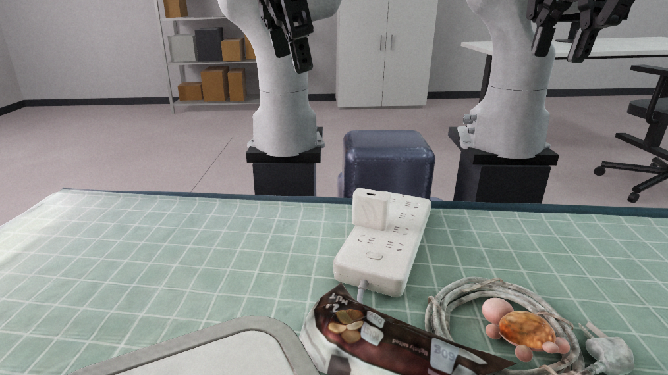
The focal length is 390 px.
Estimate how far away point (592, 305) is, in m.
0.45
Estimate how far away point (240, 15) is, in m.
0.78
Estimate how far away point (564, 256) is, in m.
0.54
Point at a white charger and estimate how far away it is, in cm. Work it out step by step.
Location: (367, 206)
Edges: (369, 228), (372, 190)
Apparent span = √((372 − 369)² + (228 − 190)²) = 38 px
Physical span ≈ 5.5 cm
Depth = focal length × physical span ÷ apparent span = 390 × 5.5 ÷ 38 = 56.4 cm
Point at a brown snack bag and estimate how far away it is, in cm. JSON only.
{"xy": [361, 345], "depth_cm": 37.9}
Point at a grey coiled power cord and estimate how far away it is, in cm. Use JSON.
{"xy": [616, 354], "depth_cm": 36.3}
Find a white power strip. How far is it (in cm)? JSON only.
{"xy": [383, 272], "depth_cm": 47.1}
